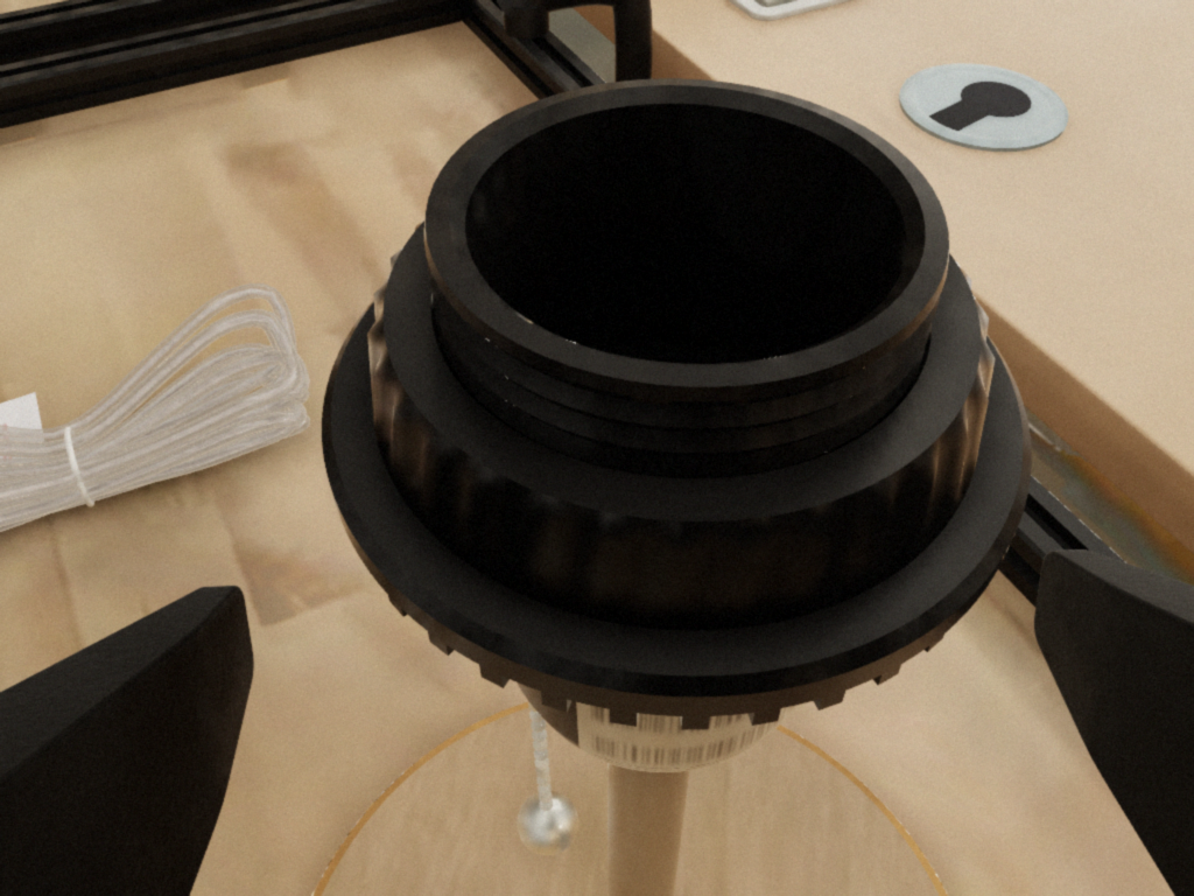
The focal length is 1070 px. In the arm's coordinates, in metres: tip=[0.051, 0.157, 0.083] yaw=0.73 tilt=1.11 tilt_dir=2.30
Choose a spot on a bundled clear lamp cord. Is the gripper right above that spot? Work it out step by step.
Bundled clear lamp cord: at (29, 478)
Going straight down, the gripper lands at: (645, 657)
Gap right in the picture ~ -0.164 m
Gap up in the picture ~ 0.157 m
Picture right, in the arm's axes = (cos(yaw), sin(yaw)) = (cos(0.73), sin(0.73)) = (0.745, 0.667)
Picture up, in the arm's axes = (-sin(yaw), cos(yaw)) = (-0.667, 0.745)
Move = gap right * picture right + gap up * picture up = -0.164 * (0.745, 0.667) + 0.157 * (-0.667, 0.745) = (-0.227, 0.008) m
Target = tip + move = (0.051, 0.157) + (-0.227, 0.008) = (-0.176, 0.165) m
Distance to move = sqrt((-0.227)**2 + 0.008**2) = 0.227 m
Lined up (within 0.02 m)? 0.227 >= 0.02, so no
